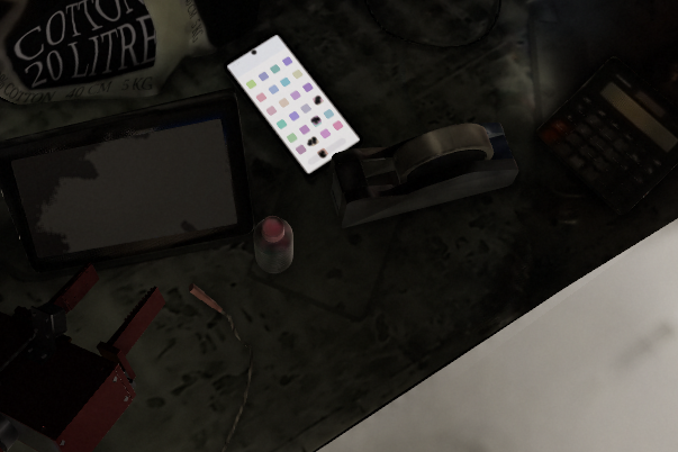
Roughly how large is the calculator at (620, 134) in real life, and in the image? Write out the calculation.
True size: about 12.9 cm
Endpoints: (576, 90), (663, 177)
Size in the image = sqrt((663 - 576)^2 + (177 - 90)^2) = 123 px
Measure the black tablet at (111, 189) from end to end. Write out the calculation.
True size: about 24.9 cm
Endpoints: (10, 213), (246, 159)
Size in the image = sqrt((246 - 10)^2 + (213 - 159)^2) = 242 px
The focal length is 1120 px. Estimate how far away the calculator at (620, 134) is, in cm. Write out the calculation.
Distance from the camera = focal length * true size / size in the image = 1120 * 12.9 / 123 = 117.5 cm
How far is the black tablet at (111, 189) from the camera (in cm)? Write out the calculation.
Distance from the camera = focal length * true size / size in the image = 1120 * 24.9 / 242 = 115.2 cm
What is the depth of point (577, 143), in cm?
120.8
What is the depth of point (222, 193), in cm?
116.4
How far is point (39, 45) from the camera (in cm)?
119.0
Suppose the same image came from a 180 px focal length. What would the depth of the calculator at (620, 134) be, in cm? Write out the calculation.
Distance from the camera = focal length * true size / size in the image = 180 * 12.9 / 123 = 18.9 cm
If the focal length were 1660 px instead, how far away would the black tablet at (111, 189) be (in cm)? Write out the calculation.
Distance from the camera = focal length * true size / size in the image = 1660 * 24.9 / 242 = 170.8 cm
